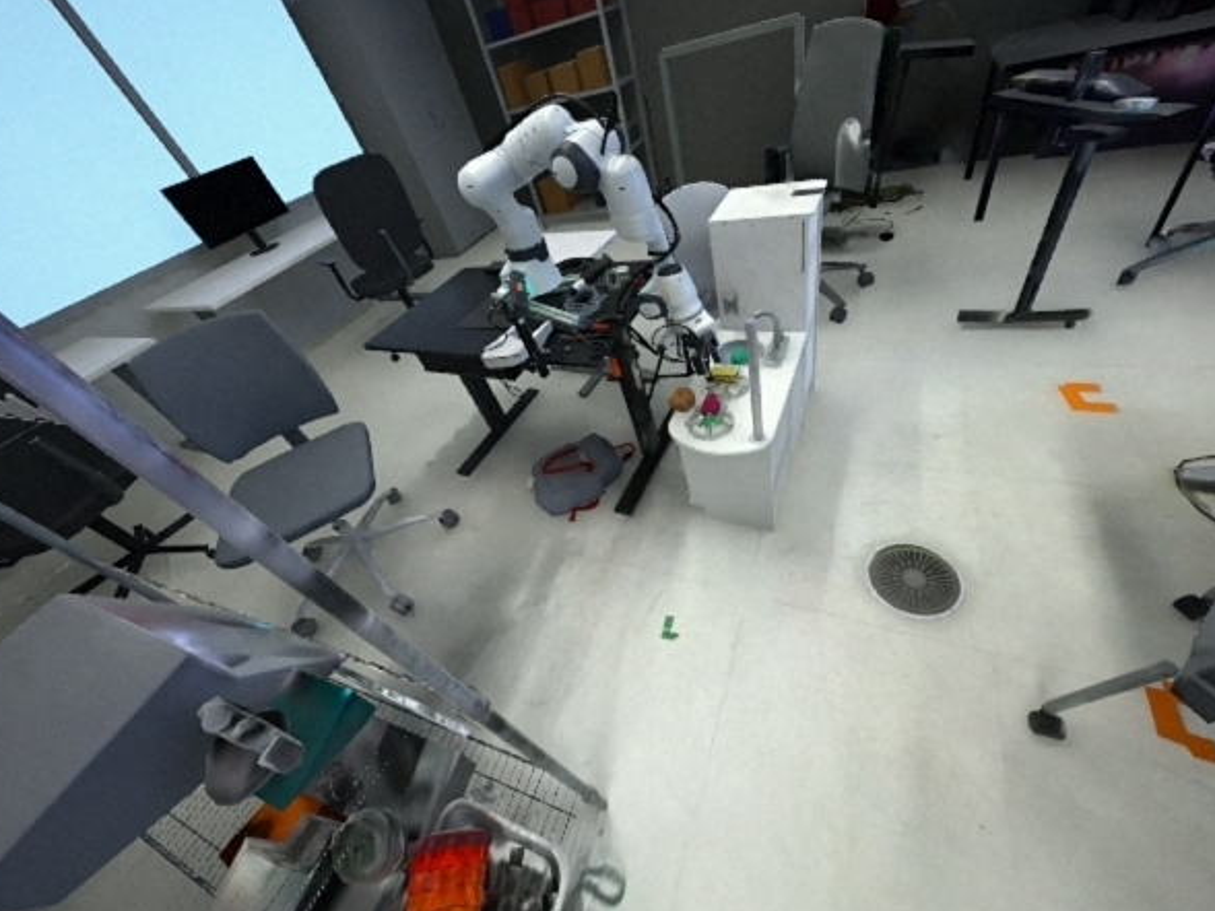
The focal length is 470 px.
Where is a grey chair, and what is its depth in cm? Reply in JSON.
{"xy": [838, 85], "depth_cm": 195.1}
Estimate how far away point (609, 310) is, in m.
1.420
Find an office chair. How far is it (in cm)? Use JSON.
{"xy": [203, 369], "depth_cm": 150.8}
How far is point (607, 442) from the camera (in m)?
2.004
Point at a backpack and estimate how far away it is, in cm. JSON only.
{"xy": [588, 473], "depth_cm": 187.0}
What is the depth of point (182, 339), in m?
1.462
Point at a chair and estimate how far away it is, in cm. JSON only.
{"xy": [1131, 275], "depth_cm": 196.7}
